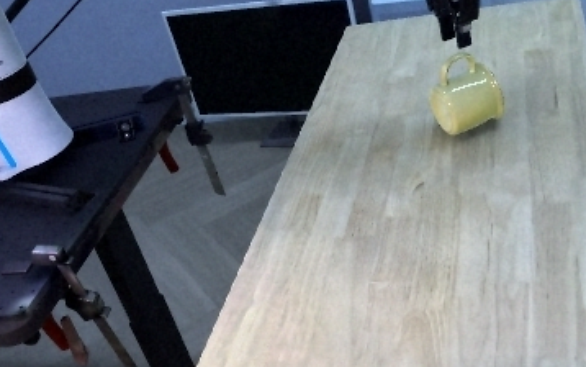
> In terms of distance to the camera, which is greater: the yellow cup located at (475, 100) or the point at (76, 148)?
the point at (76, 148)
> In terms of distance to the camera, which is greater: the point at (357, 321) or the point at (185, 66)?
the point at (185, 66)
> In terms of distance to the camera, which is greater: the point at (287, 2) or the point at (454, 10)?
the point at (287, 2)
